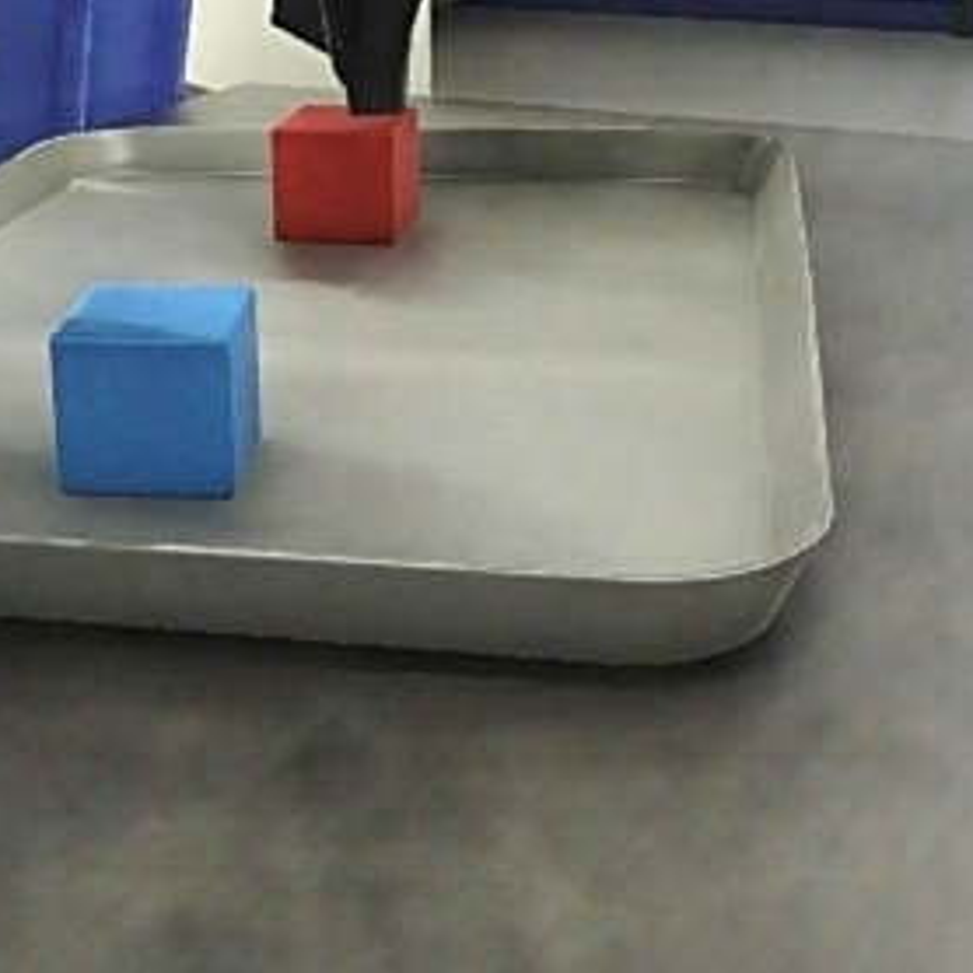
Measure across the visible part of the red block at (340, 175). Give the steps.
True span ≈ 4.7 cm
Edges: (273, 175), (420, 175)
Apparent span = 420 - 273 = 147 px
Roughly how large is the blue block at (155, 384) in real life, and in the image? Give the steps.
True span ≈ 4.6 cm
Edges: (155, 287), (155, 497)
Apparent span = 497 - 287 = 210 px
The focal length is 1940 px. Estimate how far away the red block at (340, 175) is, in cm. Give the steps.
Distance = focal length × true span / apparent span = 1940 × 4.7 / 147 = 62.0 cm
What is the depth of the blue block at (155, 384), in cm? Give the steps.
Distance = focal length × true span / apparent span = 1940 × 4.6 / 210 = 42.5 cm
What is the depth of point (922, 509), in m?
0.390
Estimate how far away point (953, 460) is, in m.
0.414
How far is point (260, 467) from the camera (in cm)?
41.6
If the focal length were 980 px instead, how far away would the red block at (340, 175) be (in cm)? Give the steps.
Distance = focal length × true span / apparent span = 980 × 4.7 / 147 = 31.3 cm
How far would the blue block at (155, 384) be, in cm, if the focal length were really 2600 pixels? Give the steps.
Distance = focal length × true span / apparent span = 2600 × 4.6 / 210 = 57.0 cm
